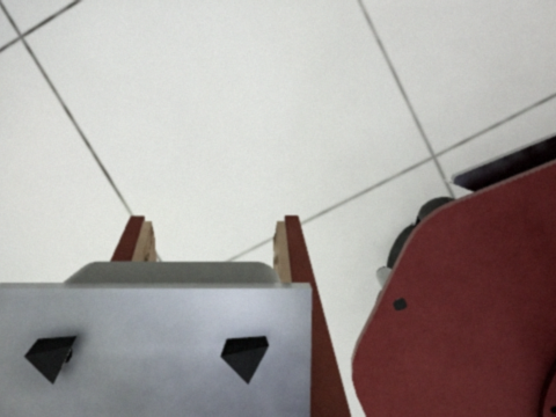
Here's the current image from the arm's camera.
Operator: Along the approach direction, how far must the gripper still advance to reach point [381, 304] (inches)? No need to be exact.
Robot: About 12 in.
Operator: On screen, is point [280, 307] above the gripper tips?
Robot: No.
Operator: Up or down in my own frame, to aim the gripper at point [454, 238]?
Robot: Down.
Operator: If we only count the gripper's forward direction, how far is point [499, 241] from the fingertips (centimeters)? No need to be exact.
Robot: About 31 cm.
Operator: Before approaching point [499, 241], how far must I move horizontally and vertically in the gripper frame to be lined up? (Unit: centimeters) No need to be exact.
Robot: 24 cm right; 21 cm down.
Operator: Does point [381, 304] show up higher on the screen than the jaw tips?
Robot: No.
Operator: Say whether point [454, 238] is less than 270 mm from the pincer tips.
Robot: No.
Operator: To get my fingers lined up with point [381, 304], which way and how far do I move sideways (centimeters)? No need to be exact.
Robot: 14 cm right.
